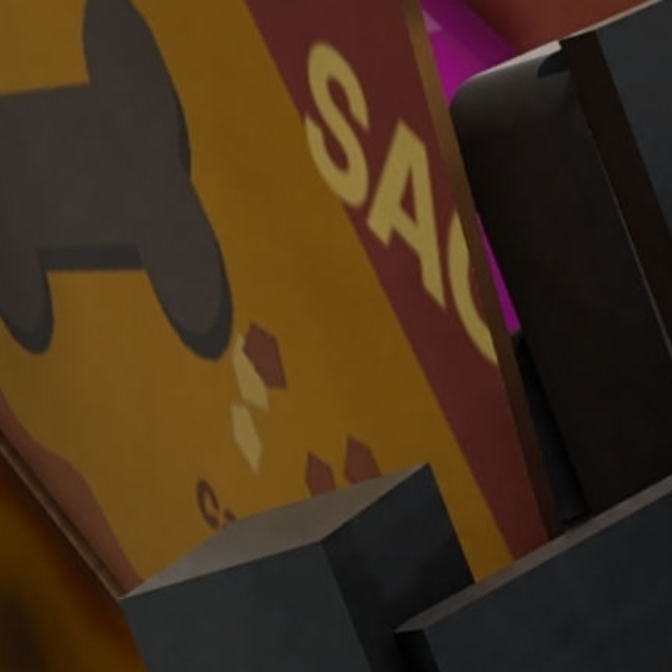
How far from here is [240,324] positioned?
444mm

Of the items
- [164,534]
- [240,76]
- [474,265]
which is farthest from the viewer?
[164,534]

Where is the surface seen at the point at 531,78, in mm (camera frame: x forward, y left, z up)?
(408, -20, 26)

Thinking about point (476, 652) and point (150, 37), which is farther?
point (150, 37)

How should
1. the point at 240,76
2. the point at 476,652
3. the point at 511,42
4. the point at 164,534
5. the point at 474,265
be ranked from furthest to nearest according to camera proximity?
the point at 511,42, the point at 164,534, the point at 240,76, the point at 474,265, the point at 476,652

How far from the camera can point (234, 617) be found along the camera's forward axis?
1.172 feet

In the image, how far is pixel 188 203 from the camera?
44.6 cm

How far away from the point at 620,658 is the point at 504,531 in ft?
0.12

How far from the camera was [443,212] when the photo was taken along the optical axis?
390mm

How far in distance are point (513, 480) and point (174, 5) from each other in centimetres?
7.0

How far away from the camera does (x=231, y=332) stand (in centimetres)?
44.8

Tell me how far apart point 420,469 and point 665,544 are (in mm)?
24

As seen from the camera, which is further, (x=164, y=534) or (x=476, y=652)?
(x=164, y=534)

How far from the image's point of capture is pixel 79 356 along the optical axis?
1.617ft

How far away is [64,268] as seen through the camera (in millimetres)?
487

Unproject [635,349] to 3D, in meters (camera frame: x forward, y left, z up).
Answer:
(0.412, -0.031, -0.001)

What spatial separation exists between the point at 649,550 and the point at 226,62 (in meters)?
0.08

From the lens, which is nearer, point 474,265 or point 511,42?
point 474,265

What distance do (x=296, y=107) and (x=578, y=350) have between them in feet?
0.13

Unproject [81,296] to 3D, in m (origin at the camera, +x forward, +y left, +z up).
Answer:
(0.485, 0.031, 0.005)

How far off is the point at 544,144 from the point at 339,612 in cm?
7.4

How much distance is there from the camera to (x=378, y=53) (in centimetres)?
39.1

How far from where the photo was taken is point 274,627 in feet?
1.17
